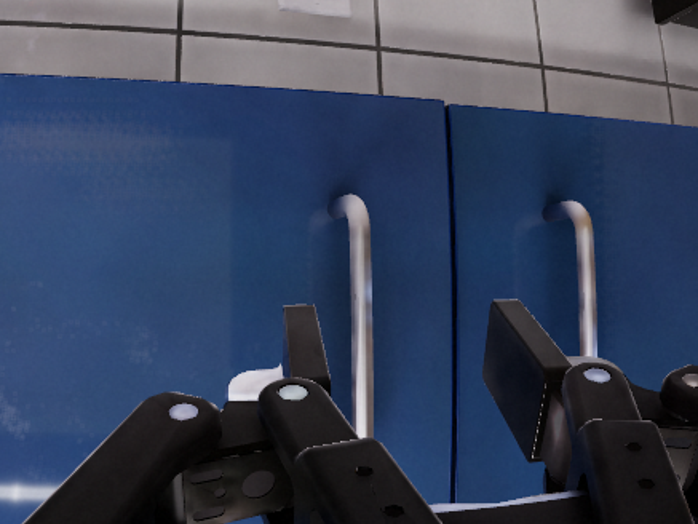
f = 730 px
At what distance from the camera does the surface at <476, 507> appear in cm? Roughly is fine. 10 centimetres
Give me the depth of the surface at <202, 472>. In cm, please. Roughly is fine. 11 centimetres
what is distance of the surface at <366, 409> to the camera
In cm, please. Roughly is fine. 27 centimetres
Which one is more distant from the lens: the surface at <162, 486> or the surface at <23, 515>? the surface at <23, 515>
Is it more than 6 centimetres from the camera to the surface at <551, 457>? yes
How far back from the lens is the surface at <419, 475> in cm? Roughly is fine. 30 centimetres
